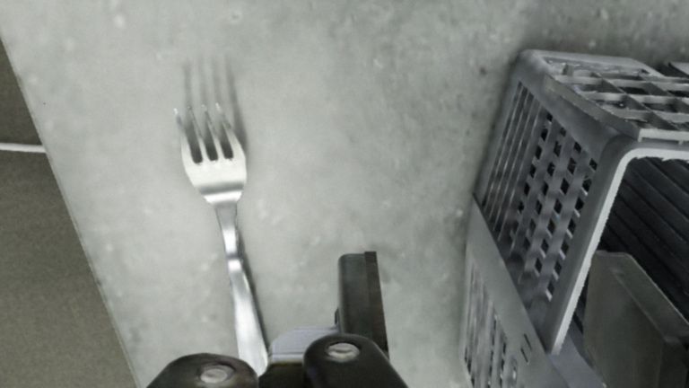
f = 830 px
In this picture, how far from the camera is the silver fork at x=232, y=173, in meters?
Estimated at 0.331 m.
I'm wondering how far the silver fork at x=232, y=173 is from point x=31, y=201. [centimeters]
Best guess: 112.3 cm.
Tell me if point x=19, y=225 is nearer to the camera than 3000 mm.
yes
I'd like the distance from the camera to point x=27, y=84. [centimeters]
Somewhere near 31.5 cm.
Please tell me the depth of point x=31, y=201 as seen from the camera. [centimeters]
About 135.3 cm from the camera.
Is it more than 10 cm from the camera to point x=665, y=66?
yes
